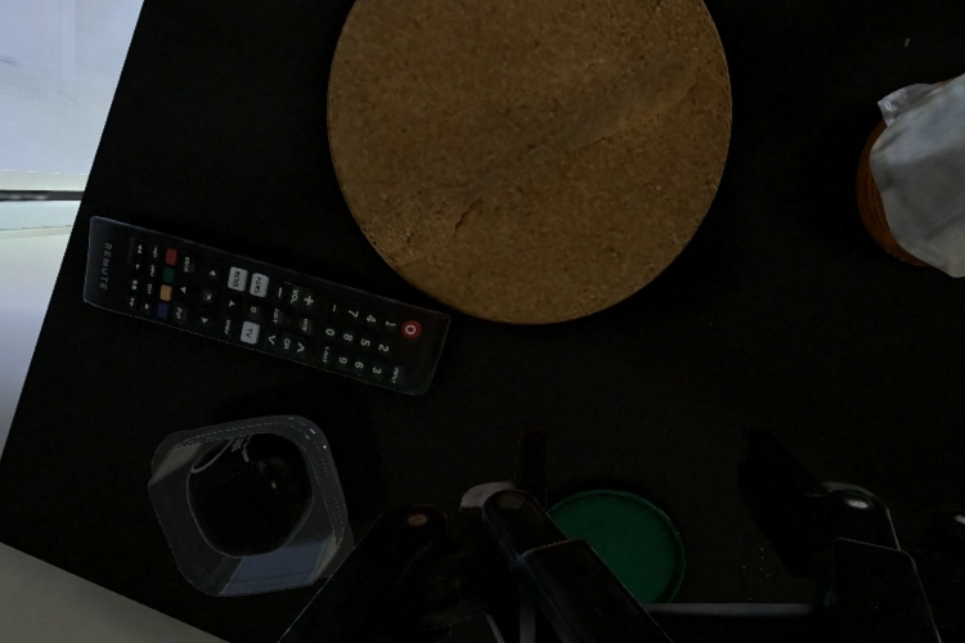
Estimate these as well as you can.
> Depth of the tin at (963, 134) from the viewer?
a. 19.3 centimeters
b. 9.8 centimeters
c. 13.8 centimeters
a
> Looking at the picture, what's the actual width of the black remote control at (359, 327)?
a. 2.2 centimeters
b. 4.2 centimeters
b
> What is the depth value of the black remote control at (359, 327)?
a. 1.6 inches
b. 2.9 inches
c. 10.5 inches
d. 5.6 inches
c
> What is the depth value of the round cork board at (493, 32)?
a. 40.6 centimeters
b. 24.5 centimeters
b
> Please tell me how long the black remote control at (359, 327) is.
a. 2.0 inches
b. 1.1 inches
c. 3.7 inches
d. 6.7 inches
d
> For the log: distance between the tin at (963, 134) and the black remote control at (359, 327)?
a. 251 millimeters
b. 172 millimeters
a
